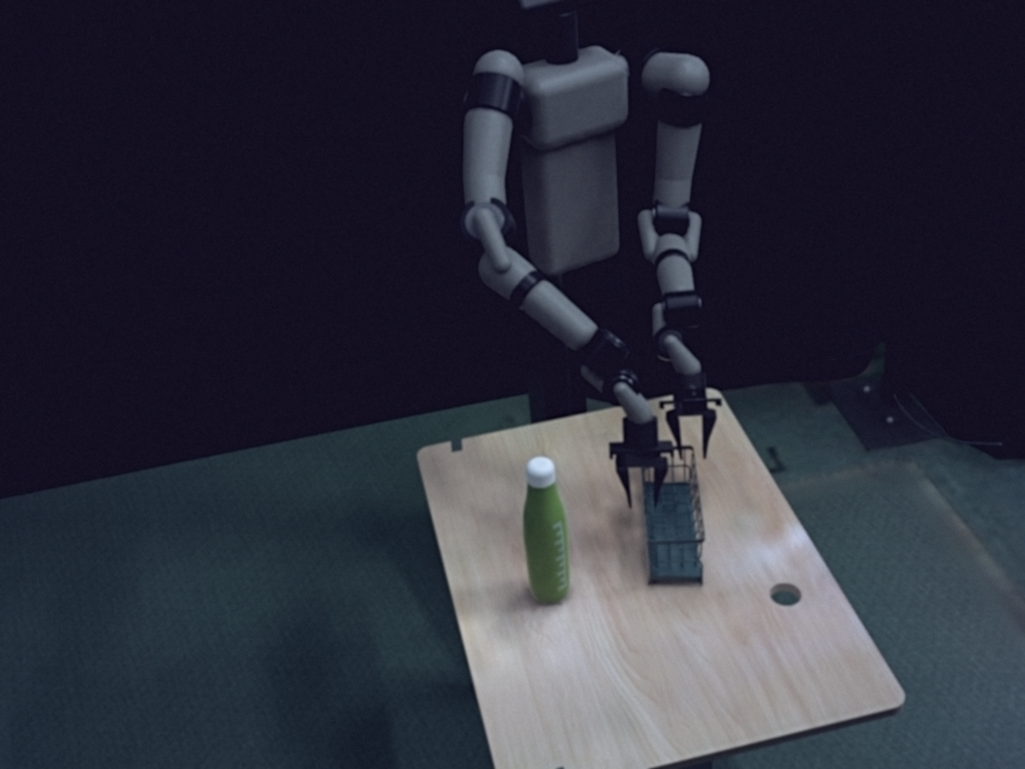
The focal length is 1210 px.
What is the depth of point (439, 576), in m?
2.978
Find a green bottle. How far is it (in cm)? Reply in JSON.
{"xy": [554, 557], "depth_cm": 188.3}
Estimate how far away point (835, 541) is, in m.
2.959
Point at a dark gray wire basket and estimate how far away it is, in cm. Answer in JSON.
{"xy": [681, 556], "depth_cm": 196.6}
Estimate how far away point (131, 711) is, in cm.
272.1
